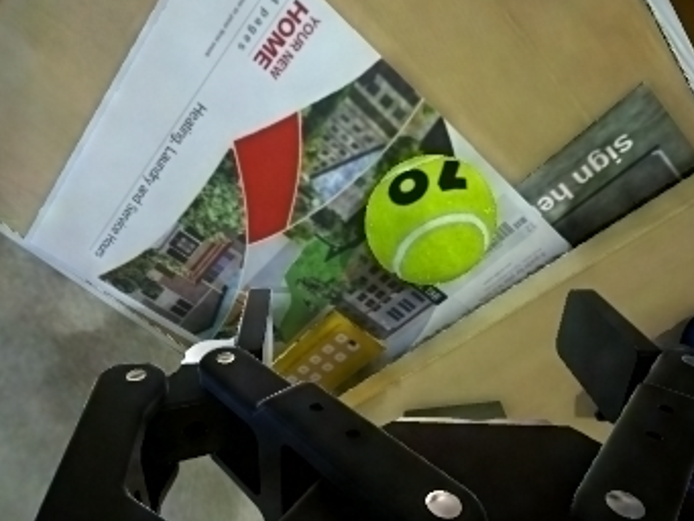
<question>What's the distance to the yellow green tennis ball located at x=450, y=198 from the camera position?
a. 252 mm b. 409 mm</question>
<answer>a</answer>
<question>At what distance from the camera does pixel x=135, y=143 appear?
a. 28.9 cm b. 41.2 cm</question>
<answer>a</answer>
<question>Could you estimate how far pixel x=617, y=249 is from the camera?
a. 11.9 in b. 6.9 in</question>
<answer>a</answer>
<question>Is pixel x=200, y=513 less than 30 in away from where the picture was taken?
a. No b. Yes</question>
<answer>b</answer>
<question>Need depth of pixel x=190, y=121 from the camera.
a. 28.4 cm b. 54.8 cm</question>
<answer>a</answer>
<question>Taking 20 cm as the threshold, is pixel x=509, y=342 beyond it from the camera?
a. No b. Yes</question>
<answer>b</answer>
